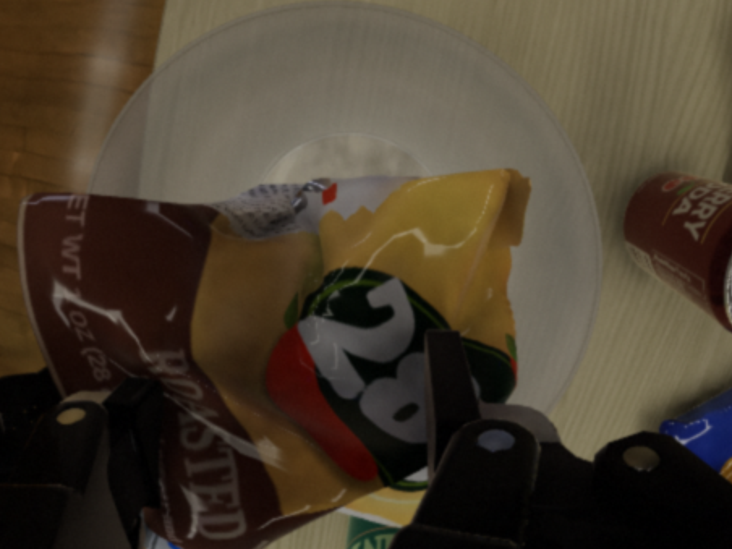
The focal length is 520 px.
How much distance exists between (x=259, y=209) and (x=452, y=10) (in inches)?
7.13

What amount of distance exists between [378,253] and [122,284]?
0.159ft

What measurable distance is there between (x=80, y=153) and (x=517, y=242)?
43.85 inches

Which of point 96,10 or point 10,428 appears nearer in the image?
point 10,428

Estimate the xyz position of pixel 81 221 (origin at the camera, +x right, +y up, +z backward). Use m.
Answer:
(-0.047, 0.008, -0.078)

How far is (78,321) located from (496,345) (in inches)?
3.42

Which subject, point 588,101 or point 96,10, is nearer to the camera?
point 588,101

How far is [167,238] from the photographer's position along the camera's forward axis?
82mm

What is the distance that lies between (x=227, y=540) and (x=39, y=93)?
3.950 feet

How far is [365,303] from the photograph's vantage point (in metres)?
0.105

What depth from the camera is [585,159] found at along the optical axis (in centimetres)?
24.6

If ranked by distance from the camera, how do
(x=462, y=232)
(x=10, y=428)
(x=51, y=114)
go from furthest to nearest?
(x=51, y=114) > (x=10, y=428) > (x=462, y=232)

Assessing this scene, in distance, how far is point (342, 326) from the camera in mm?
105

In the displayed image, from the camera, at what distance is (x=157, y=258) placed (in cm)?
8.1

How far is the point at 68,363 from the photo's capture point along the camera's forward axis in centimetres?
8.2

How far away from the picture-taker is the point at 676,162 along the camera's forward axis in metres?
0.241

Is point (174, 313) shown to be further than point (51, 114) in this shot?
No

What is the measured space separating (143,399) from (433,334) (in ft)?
0.184

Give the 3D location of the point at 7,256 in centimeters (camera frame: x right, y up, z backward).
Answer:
(-88.0, 3.6, -106.9)

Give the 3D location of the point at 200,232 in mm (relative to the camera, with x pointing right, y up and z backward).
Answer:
(-28, 7, -85)

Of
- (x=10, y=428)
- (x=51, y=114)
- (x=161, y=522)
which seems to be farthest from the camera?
(x=51, y=114)

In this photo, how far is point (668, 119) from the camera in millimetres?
235

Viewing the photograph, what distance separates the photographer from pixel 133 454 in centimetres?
7.6
